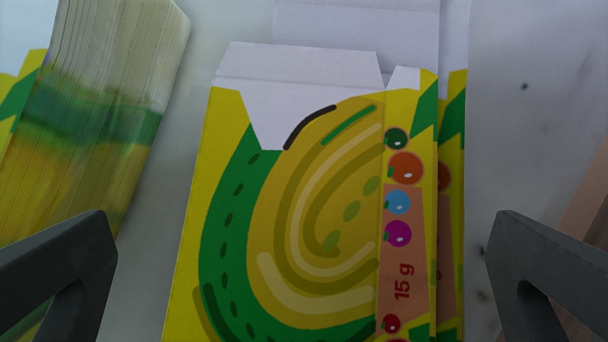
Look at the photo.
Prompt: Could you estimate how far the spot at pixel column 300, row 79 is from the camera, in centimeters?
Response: 13.7cm.

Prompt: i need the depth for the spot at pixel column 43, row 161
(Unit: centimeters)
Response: 13.8cm.

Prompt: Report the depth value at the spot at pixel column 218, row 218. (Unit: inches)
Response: 4.9in.

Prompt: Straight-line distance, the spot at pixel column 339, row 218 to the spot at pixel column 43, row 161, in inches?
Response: 3.8in.

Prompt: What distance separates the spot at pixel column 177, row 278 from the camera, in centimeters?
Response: 11.9cm.

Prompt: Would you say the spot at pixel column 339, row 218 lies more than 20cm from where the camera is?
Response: No.

